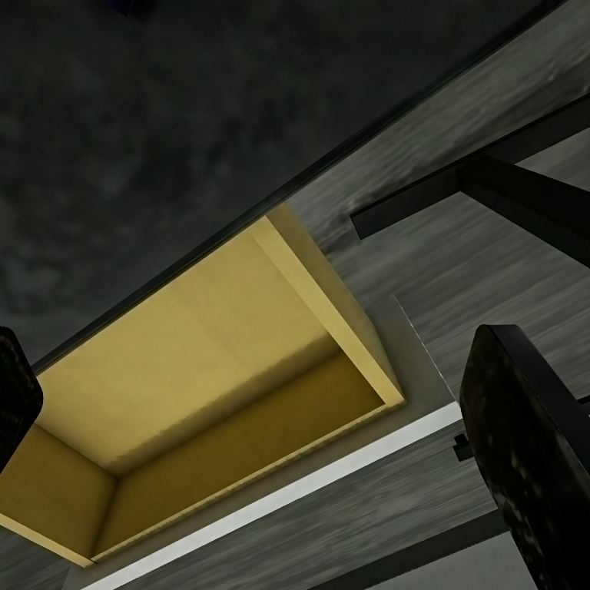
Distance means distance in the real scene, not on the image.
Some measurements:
The distance of pixel (117, 256) from pixel (167, 220) is about 2.4 cm.
The distance of pixel (414, 262) from pixel (105, 203) is about 107.8 cm.
The distance of pixel (160, 337) from pixel (531, 73) is about 103.4 cm.
Judging by eye, pixel (414, 262) is 113.0 cm from the camera.
